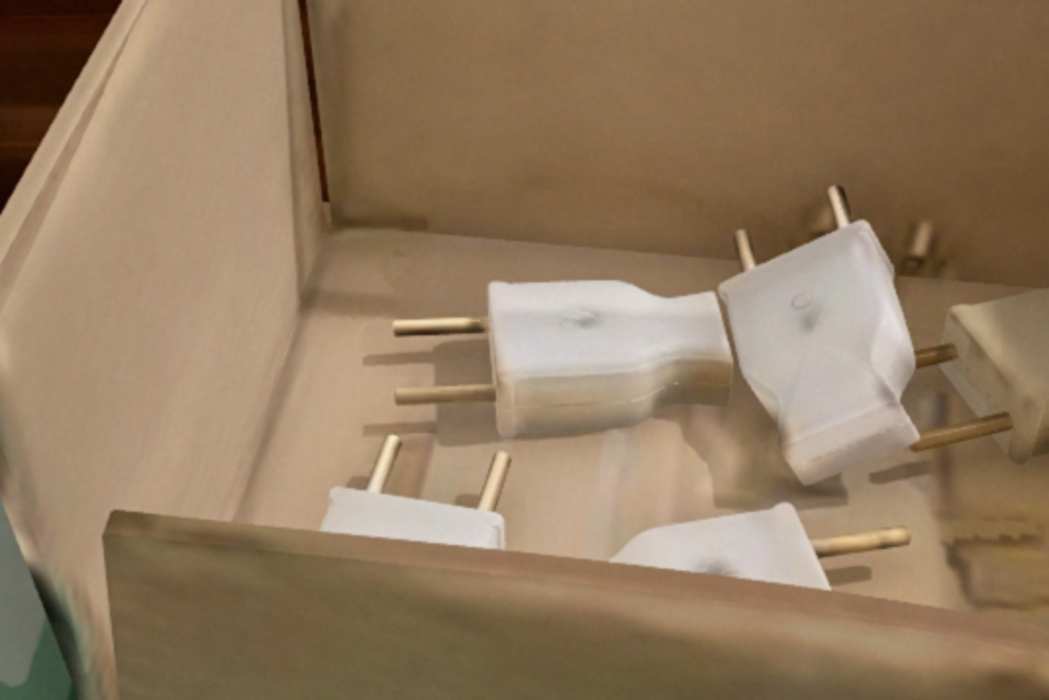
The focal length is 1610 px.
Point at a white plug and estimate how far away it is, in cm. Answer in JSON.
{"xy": [846, 304], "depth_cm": 27.5}
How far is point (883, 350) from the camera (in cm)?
26.8
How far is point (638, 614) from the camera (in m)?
0.140
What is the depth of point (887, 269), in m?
0.290
